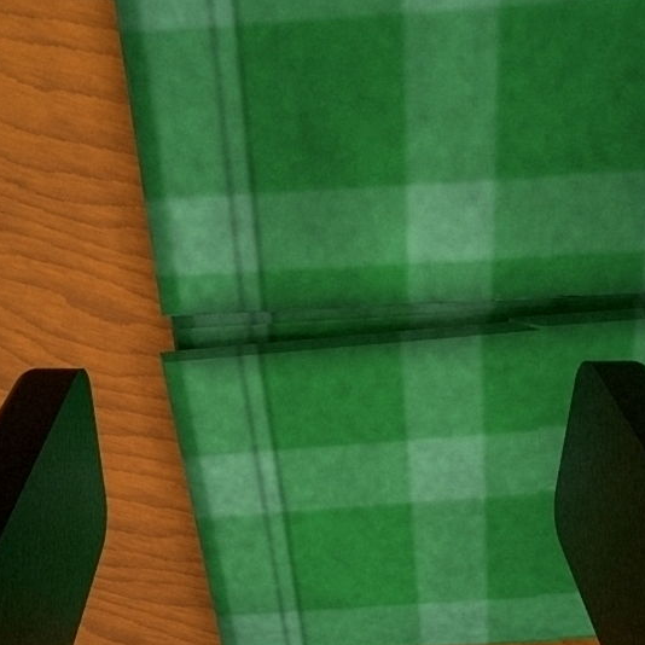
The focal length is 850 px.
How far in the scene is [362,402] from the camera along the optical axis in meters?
0.157

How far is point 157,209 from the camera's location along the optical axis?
0.470 ft

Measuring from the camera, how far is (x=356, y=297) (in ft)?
0.487

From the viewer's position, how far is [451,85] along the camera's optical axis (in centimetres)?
13.5

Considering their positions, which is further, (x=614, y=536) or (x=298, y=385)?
(x=298, y=385)

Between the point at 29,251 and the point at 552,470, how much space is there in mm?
106

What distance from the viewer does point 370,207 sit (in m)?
0.142

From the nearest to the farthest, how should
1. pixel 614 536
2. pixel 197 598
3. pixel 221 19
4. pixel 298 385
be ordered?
1. pixel 614 536
2. pixel 221 19
3. pixel 298 385
4. pixel 197 598

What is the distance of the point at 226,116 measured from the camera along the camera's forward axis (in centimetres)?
13.7

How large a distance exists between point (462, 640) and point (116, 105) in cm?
12.9

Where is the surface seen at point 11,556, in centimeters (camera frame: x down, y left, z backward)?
(1.7, 2.3, -6.2)

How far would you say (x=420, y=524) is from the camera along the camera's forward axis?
0.168m

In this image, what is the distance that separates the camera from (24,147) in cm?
14.9

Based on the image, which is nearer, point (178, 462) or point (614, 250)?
point (614, 250)

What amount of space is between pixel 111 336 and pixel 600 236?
90 millimetres

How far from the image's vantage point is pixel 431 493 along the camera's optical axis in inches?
6.49

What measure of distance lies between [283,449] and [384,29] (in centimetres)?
7.7

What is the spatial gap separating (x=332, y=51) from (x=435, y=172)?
2.5cm

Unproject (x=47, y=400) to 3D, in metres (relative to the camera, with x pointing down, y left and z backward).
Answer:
(0.007, 0.025, -0.077)

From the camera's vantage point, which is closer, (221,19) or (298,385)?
(221,19)

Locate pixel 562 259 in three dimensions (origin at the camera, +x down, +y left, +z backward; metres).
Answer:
(-0.011, -0.040, -0.145)

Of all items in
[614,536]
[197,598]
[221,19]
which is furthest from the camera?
[197,598]

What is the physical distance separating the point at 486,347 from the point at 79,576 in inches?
3.55
